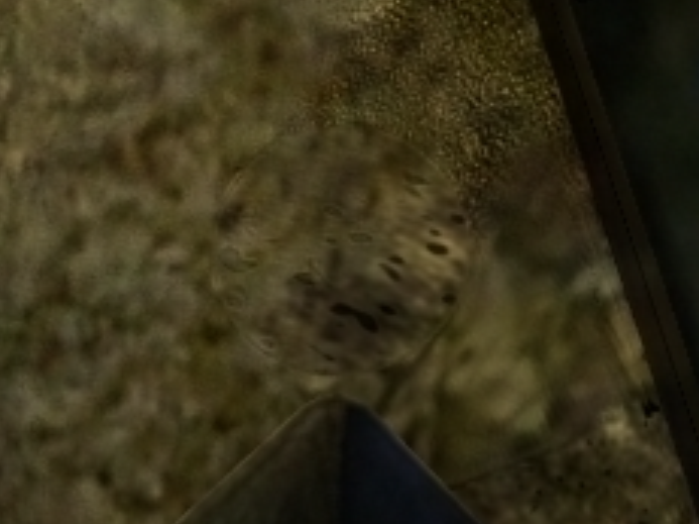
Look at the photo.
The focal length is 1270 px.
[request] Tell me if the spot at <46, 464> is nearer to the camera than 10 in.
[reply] No
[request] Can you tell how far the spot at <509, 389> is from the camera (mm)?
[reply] Around 458 mm
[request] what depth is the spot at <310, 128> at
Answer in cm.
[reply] Around 48.3 cm
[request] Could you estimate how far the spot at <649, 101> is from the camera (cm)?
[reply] Around 42.9 cm
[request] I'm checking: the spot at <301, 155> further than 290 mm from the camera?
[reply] Yes
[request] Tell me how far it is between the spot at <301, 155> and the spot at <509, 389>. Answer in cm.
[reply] Around 11.7 cm
